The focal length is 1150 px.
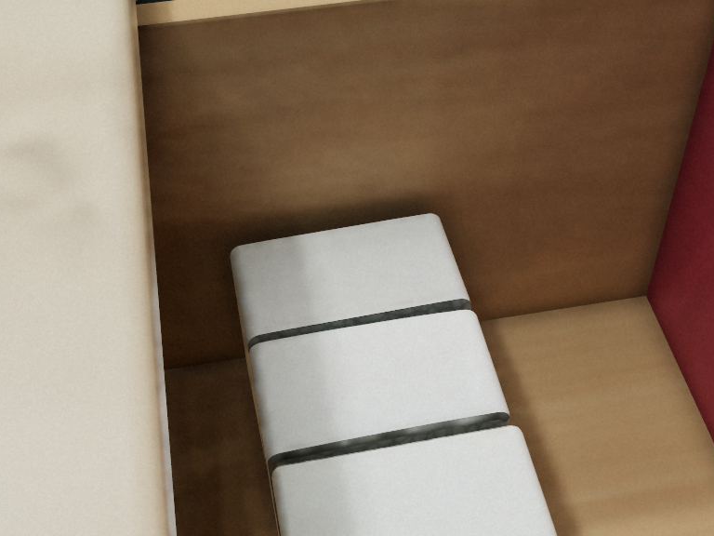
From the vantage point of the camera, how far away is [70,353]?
0.357ft

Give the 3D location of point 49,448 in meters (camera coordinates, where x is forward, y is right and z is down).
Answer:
(0.102, -0.027, 0.016)

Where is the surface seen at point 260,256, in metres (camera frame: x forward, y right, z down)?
(0.193, -0.016, -0.002)

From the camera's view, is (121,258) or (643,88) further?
(643,88)

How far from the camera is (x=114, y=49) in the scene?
14.0 cm

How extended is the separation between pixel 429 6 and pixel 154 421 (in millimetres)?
91

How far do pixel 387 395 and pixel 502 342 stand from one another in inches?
2.33

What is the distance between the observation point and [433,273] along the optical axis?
189 millimetres

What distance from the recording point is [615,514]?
0.201 meters

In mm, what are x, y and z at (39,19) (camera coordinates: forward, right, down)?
(144, -39, -31)

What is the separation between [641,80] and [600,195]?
0.087ft

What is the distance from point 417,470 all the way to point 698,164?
7.8 cm

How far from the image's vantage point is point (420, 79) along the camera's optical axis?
182 millimetres

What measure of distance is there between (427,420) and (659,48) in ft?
0.236

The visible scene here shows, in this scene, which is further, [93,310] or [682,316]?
[682,316]

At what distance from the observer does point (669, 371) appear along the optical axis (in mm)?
221

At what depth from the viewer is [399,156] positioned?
0.194 m

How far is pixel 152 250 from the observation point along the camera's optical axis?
0.126 m

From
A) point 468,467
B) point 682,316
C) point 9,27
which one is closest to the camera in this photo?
point 9,27

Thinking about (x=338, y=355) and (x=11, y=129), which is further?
(x=338, y=355)

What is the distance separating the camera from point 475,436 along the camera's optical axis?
0.550 feet

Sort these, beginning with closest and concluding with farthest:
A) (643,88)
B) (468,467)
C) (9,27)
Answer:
1. (9,27)
2. (468,467)
3. (643,88)
